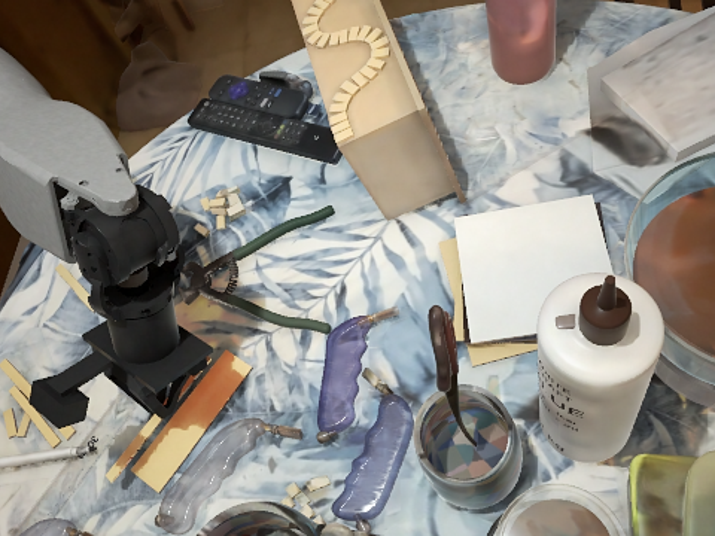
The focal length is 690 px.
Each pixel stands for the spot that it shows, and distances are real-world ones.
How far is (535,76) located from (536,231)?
0.740 feet

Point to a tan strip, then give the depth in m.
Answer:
[152,425], 0.698 m

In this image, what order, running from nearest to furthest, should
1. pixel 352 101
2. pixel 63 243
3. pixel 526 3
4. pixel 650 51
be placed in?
pixel 63 243
pixel 352 101
pixel 526 3
pixel 650 51

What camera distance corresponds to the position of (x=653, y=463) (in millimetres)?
532

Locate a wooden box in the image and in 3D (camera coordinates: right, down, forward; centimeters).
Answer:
(385, 88), at (2.7, -17.7, 67.8)

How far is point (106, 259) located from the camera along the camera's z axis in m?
0.540

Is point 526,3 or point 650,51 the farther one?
point 650,51

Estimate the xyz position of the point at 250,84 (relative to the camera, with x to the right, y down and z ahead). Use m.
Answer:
(-0.140, -0.244, 0.920)

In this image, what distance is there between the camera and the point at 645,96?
763 millimetres

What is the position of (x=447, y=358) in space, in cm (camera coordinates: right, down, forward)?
(6.7, 6.7, 51.1)

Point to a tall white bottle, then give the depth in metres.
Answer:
(601, 404), 0.462 metres

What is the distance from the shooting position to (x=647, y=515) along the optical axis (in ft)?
1.693

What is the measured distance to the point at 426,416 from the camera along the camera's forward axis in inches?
22.69

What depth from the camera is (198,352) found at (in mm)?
632

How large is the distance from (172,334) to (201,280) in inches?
7.12

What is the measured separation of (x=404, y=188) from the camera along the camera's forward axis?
0.746 meters

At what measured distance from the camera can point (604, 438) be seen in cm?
53.7

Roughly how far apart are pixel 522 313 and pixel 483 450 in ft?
0.454

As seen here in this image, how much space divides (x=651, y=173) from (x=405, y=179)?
26.9 cm

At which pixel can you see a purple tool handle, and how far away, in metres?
(371, 489), 0.630 metres

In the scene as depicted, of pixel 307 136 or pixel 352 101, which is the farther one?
pixel 307 136
